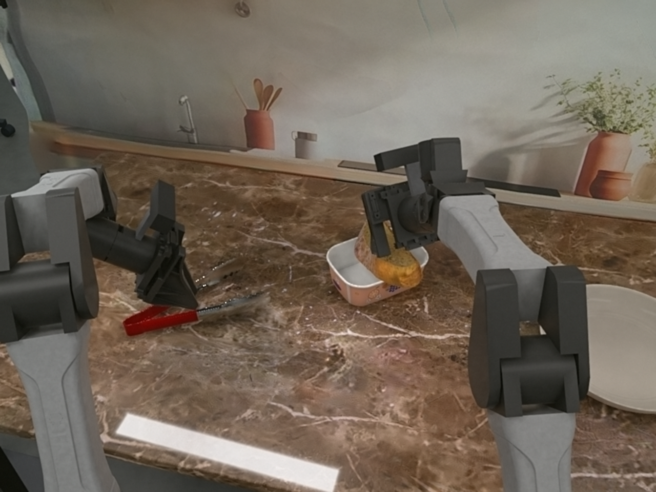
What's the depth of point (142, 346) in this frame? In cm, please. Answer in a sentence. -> The depth is 95.6 centimetres.
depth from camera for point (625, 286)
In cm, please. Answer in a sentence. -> I'd estimate 106.6 centimetres.
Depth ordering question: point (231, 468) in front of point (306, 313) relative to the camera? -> yep
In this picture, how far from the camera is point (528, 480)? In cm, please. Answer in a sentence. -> That's 51.5 centimetres.
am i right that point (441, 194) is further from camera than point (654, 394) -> nope
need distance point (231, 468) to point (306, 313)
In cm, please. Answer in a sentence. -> It comes to 29.6 centimetres.
